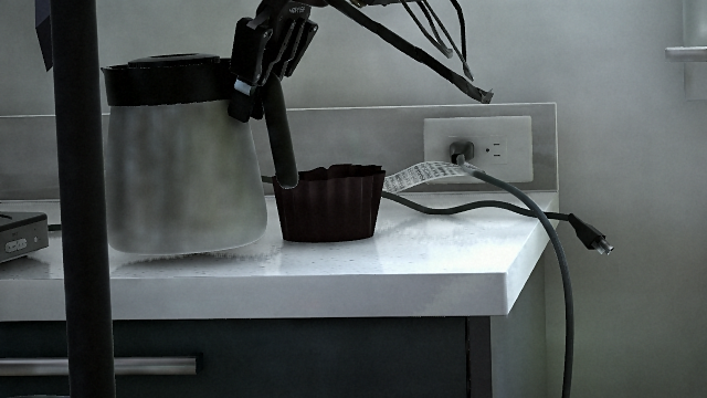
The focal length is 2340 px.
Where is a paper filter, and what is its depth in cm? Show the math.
Location: (352, 205)
Edge pixels: (277, 209), (380, 199)
Size in pixels = sqrt((380 - 277)^2 + (209 - 199)^2) = 103 px
Real size: about 10.3 cm
Distance = focal length * real size / size in pixels = 2340 * 10.3 / 103 = 234.0 cm
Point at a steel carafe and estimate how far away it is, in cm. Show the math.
Location: (201, 170)
Edge pixels: (176, 66), (189, 252)
Size in pixels = sqrt((189 - 176)^2 + (252 - 66)^2) = 186 px
Real size: about 17.2 cm
Distance = focal length * real size / size in pixels = 2340 * 17.2 / 186 = 216.4 cm
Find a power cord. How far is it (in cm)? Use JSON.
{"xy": [453, 211], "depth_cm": 248.3}
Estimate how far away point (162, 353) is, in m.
2.127
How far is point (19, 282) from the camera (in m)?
2.120
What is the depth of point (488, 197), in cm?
264.6
